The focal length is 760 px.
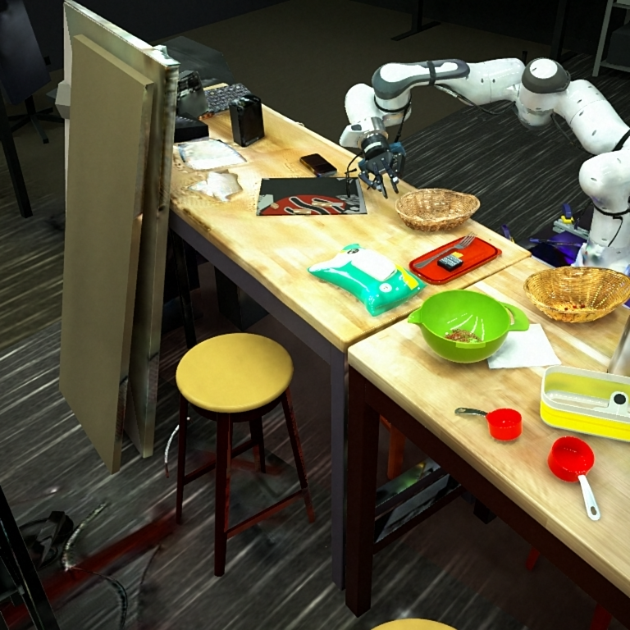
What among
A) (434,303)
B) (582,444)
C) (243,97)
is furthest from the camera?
(243,97)

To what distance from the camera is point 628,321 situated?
1.46 metres

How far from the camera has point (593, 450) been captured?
138.9cm

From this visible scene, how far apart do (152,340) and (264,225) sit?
0.60m

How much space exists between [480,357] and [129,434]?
1585 mm

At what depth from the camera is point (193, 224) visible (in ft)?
6.91

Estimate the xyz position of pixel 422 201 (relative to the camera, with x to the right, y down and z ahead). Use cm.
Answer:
(29.6, -31.2, 209.0)

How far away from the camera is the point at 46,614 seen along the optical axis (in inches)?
69.84

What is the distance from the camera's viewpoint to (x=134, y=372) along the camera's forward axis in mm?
2561

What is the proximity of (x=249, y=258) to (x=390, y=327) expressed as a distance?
440mm

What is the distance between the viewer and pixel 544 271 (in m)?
1.74

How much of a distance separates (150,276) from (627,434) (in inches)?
56.62

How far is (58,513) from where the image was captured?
2.34 metres

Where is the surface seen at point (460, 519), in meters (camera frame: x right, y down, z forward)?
(0.467, 0.656, 2.440)

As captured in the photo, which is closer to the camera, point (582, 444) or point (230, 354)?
point (582, 444)

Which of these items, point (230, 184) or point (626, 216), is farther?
point (230, 184)

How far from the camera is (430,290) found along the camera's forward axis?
5.906 feet
